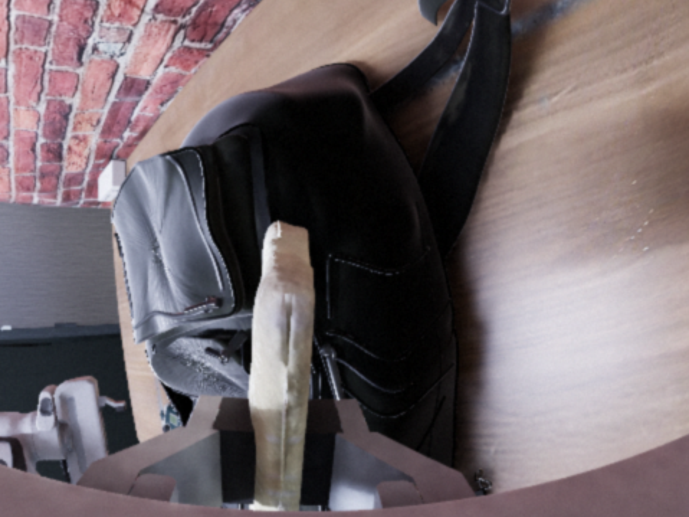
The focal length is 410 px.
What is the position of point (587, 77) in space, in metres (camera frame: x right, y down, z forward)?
(0.186, -0.130, 0.253)

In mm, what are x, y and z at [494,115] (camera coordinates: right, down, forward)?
(117, -106, 290)

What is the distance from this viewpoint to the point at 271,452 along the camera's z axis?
0.210 feet

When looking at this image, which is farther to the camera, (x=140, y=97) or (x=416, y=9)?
(x=140, y=97)

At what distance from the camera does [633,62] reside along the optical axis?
8.93 inches

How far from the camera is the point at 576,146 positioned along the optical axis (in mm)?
266

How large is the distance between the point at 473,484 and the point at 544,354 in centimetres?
13.5

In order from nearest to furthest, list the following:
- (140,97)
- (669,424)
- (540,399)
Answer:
1. (669,424)
2. (540,399)
3. (140,97)

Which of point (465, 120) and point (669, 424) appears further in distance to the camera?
point (465, 120)

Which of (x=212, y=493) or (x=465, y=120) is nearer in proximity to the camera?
(x=212, y=493)

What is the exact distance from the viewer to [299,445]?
6.5 cm

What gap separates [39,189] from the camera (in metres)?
0.898

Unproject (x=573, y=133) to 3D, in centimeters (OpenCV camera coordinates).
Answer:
(17.3, -8.9, 26.7)

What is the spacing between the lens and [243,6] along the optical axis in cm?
54.6

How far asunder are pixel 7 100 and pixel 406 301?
81.7 cm

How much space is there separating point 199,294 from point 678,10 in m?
0.415

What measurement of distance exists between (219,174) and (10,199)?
1103 millimetres

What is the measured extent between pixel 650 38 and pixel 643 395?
25.0 centimetres

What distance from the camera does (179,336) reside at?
412mm

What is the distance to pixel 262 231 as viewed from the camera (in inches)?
10.40

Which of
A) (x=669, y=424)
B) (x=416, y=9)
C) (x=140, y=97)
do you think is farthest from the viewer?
(x=140, y=97)

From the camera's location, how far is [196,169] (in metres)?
0.253

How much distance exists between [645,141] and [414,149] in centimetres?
20.1
